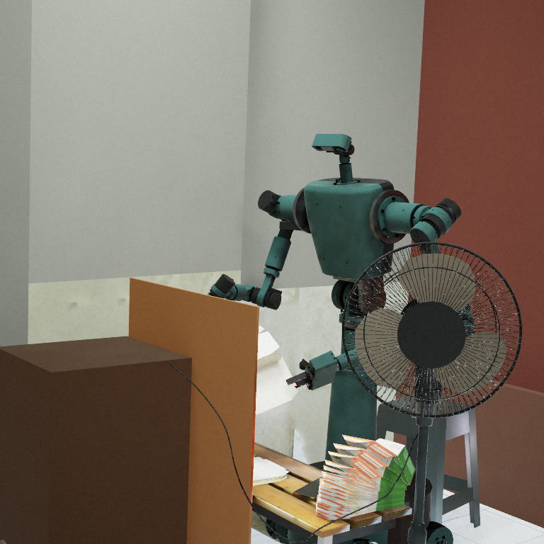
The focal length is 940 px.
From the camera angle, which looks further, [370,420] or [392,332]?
[370,420]

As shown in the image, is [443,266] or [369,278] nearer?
[443,266]

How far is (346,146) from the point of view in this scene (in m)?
2.925

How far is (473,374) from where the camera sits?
7.308ft

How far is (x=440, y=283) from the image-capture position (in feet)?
7.257

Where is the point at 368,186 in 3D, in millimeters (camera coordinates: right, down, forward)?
(299, -264, 2905)

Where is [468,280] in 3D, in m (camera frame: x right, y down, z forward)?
(0.465, 0.019, 2.220)

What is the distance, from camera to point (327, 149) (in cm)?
300.2

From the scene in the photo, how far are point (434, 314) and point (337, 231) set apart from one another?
88.7 centimetres

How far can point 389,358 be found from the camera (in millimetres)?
2238

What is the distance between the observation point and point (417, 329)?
7.126ft

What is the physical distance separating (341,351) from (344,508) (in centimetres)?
84.4

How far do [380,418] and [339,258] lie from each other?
2.654ft

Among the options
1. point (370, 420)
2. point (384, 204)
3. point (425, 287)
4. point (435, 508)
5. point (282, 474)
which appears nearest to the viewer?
point (425, 287)

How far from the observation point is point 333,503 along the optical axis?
2387mm

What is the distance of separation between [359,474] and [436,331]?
478 millimetres

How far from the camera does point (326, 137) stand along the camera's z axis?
298.0 centimetres
